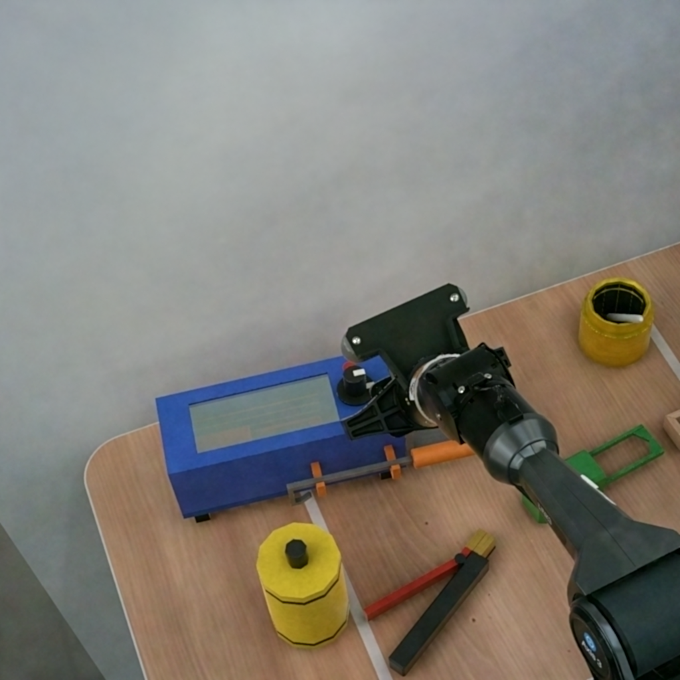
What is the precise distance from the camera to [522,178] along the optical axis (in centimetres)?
139.2

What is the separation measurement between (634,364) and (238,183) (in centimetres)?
52.3

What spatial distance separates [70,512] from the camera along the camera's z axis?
156.7cm

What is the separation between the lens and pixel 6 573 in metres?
2.226

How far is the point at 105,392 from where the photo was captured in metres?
1.419

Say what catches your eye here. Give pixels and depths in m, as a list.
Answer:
- yellow cylinder [303,576]: 1.228 m
- hook [433,458]: 1.326 m
- green caddy [585,464]: 1.365 m

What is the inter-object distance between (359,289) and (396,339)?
0.305 meters

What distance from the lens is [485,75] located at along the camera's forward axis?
1256 mm

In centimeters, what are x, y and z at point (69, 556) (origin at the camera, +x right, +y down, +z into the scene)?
(-34.1, 27.2, 164.0)

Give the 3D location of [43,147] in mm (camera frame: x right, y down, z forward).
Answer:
(-258, -167, 1134)

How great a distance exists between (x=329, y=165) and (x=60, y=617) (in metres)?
1.185

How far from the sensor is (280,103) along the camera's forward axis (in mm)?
1191

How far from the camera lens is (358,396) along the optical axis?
1334mm

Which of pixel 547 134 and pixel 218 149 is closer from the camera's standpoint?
pixel 218 149

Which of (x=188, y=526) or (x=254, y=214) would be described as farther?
(x=188, y=526)

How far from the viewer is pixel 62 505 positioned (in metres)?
1.549

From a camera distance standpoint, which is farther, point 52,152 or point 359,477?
point 359,477

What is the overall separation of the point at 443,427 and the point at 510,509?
0.383 meters
